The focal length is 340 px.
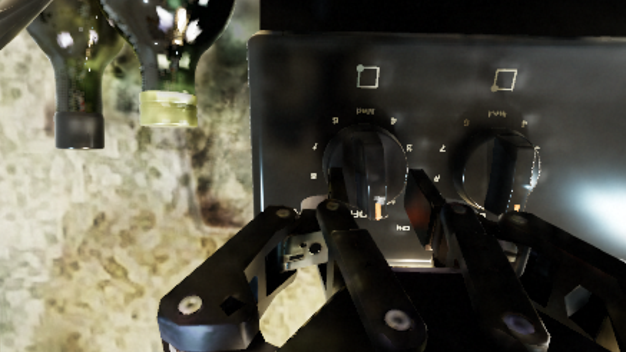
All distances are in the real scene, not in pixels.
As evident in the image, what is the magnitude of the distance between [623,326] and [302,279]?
0.240 m

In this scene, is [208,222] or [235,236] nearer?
[235,236]

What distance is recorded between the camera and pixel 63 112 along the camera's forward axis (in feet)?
0.742

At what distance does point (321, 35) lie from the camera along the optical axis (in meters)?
0.178

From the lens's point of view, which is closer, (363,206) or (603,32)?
(363,206)

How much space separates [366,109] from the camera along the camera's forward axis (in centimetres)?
18.9

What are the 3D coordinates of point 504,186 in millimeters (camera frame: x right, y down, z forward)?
(100, 5, 183)

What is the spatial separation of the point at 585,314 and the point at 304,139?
0.138 meters

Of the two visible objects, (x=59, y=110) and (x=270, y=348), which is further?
(x=59, y=110)

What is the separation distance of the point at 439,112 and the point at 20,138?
1.098 feet

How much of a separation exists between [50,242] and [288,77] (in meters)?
0.268

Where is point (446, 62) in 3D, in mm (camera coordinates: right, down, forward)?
(70, -60, 181)

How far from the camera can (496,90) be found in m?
0.188

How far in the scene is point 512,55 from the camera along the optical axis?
181 mm

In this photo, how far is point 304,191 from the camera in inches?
8.13

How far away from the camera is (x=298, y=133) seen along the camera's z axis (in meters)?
0.193

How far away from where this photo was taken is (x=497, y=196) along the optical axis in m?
0.189
